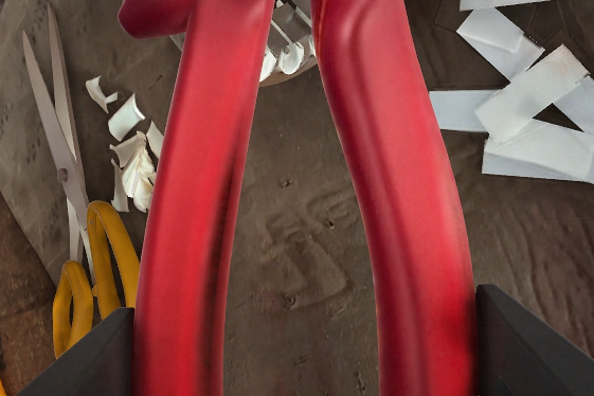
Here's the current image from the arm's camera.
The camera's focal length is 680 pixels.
Gripper needs to go left or right to reach the yellow handled scissors at (x=92, y=233)? Hmm, left.
How far laterally do the gripper fingers have to travel to be aligned with point (x=569, y=190), in cm? My estimate is 8.7 cm right.
Distance the end effector must still advance to draw level with the yellow handled scissors at (x=92, y=233), in cm? 23.3 cm more.
How far away along the pointing direction is point (x=261, y=265) from the gripper fingertips, in cm? Point (x=261, y=265) is 16.3 cm ahead.
